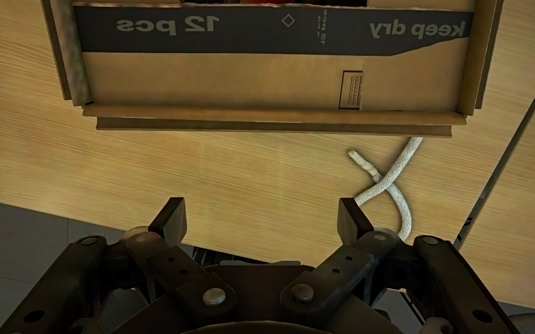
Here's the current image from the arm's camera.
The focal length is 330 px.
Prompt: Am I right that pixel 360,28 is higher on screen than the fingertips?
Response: Yes.

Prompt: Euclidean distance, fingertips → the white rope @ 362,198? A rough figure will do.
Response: 43 centimeters.

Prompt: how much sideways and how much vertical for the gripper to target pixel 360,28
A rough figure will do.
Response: Right by 8 centimeters / up by 10 centimeters.

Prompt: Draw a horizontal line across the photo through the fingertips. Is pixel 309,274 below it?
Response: Yes.

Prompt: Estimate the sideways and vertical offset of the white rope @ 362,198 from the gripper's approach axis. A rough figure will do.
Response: Right by 17 centimeters / down by 16 centimeters.

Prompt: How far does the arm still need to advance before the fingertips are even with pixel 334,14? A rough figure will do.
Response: 11 centimeters.

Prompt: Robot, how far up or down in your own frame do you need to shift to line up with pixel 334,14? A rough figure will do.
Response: Up by 11 centimeters.

